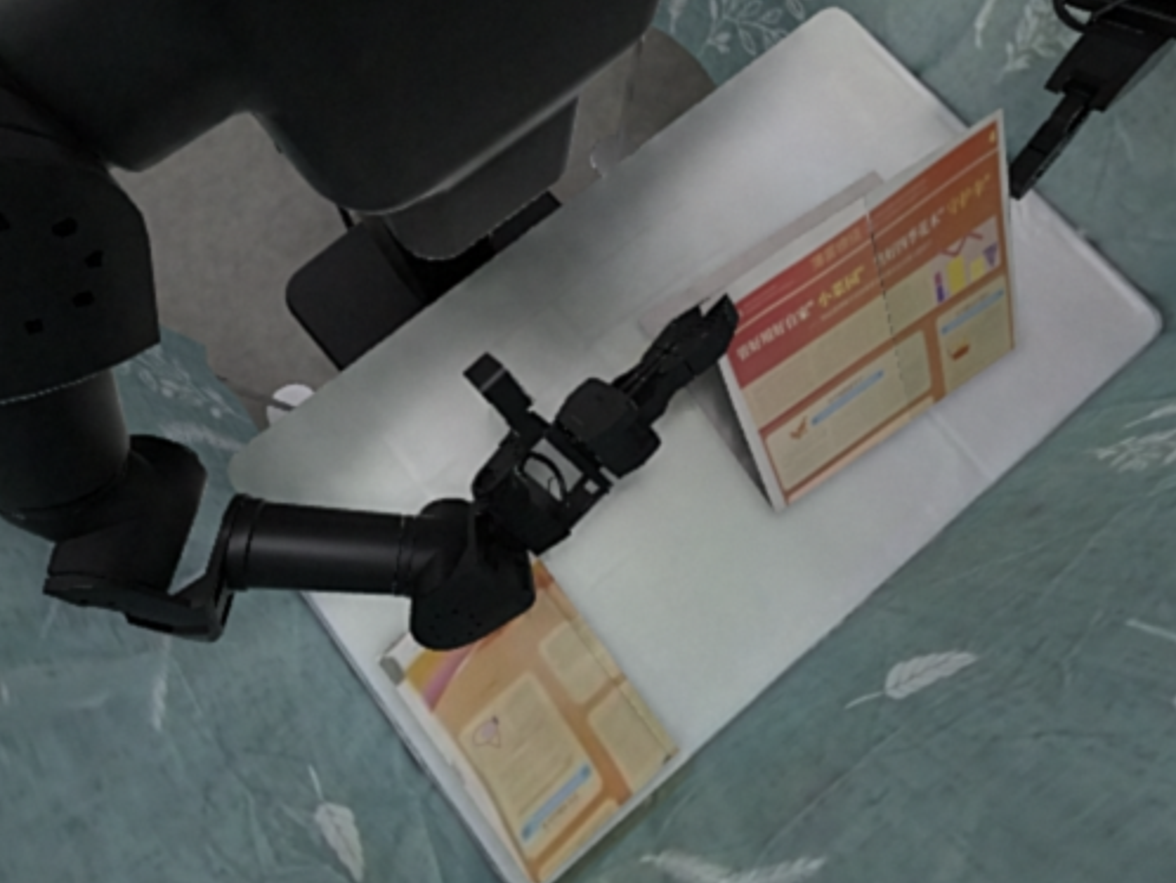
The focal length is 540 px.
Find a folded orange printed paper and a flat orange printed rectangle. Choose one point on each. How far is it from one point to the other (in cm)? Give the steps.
Folded orange printed paper: at (900, 263), depth ≈ 54.0 cm
Flat orange printed rectangle: at (530, 702), depth ≈ 56.4 cm
Offset across the image ≈ 58.4 cm
Depth offset = 56.4 - 54.0 = 2.4 cm
Straight-line distance = √(offset across the image² + depth offset²) = √(58.4² + 2.4²) = 58.4 cm
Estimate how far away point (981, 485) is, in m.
0.612
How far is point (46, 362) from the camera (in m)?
0.207
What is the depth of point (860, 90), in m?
0.695
